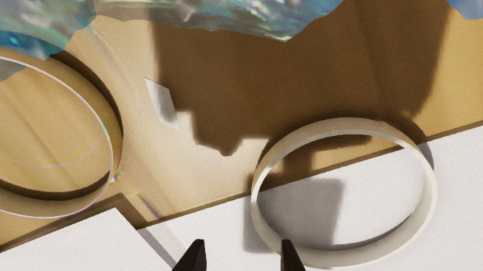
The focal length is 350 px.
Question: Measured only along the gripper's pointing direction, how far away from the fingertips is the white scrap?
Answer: 1.5 inches ahead.

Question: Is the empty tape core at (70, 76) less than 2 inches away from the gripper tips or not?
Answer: no

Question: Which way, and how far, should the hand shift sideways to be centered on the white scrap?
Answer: Just about 1.3 inches to the left.

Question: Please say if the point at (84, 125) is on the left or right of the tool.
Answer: Left, I think.

